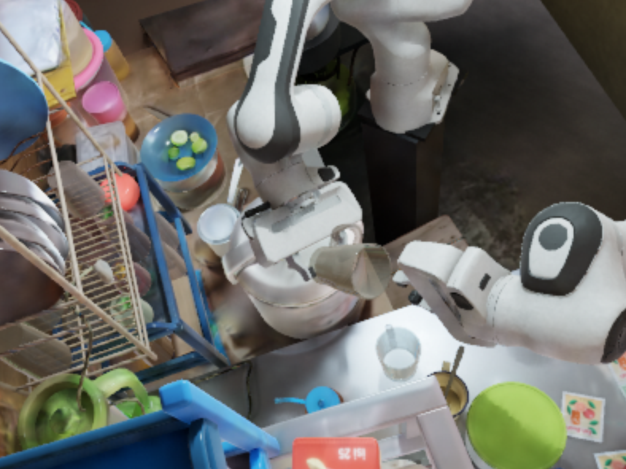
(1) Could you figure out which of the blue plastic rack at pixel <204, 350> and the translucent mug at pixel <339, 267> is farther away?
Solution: I'd go with the blue plastic rack.
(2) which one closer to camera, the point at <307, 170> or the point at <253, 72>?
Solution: It's the point at <253, 72>.
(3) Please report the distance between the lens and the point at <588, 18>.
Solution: Depth: 234.2 centimetres.
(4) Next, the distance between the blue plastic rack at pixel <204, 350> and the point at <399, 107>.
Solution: About 66.0 centimetres.
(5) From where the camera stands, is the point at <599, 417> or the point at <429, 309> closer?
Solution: The nearer one is the point at <429, 309>.
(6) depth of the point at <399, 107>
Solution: Depth: 137.0 centimetres.
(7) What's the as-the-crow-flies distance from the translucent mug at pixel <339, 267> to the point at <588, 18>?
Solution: About 188.9 centimetres, straight-line.
